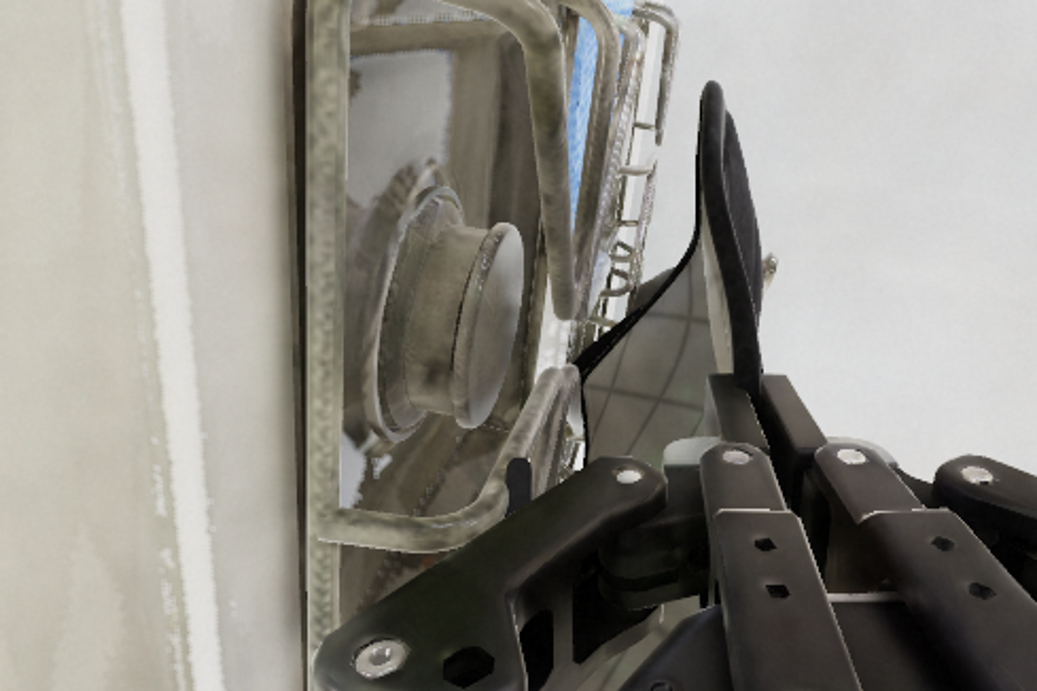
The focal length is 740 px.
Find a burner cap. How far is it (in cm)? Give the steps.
Location: (488, 340)
Endpoints: (466, 427), (507, 222)
Span in the image = √((507 - 466)² + (427 - 222)²) = 209 px
Physical span ≈ 6.3 cm
Distance from the camera = focal length · physical span / span in the image = 740 · 6.3 / 209 = 22.3 cm
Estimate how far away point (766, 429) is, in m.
0.15
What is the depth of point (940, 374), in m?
0.88
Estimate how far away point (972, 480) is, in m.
0.12
